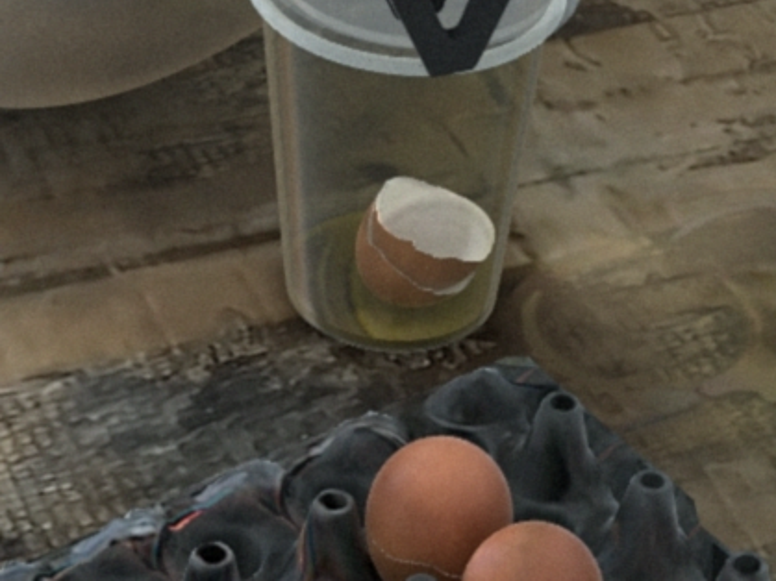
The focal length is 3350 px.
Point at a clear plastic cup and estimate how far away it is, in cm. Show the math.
Pixel: (438, 150)
Edge pixels: (274, 147), (516, 193)
Size in the image = √((516 - 274)² + (193 - 147)²) = 246 px
Actual size ≈ 8.5 cm
Distance from the camera = focal length · actual size / size in the image = 3350 · 8.5 / 246 = 115.8 cm
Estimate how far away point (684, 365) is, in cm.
119.0
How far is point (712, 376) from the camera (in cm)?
118.6
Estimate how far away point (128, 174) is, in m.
1.250
